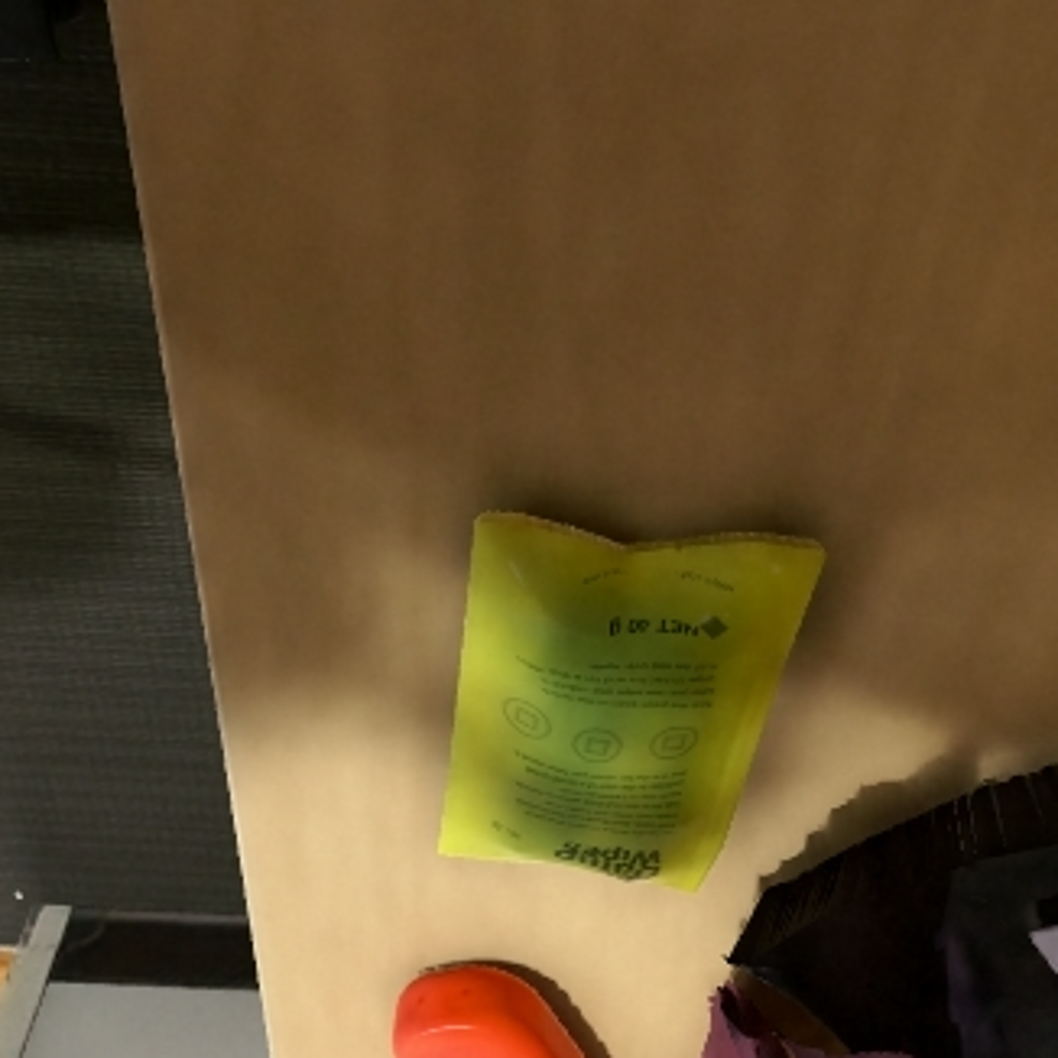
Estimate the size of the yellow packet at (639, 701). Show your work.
Real size: about 5.9 cm
Opposite edges: (458, 681), (765, 716)
Size in the image = sqrt((765 - 458)^2 + (716 - 681)^2) = 309 px
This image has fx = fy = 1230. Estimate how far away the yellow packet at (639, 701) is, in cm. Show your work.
Depth = focal length * real size / size in the image = 1230 * 5.9 / 309 = 23.5 cm
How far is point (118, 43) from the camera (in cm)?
17.0
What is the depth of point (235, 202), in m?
0.184
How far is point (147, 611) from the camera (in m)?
1.280
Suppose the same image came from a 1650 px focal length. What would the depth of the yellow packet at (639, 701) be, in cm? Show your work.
Depth = focal length * real size / size in the image = 1650 * 5.9 / 309 = 31.5 cm
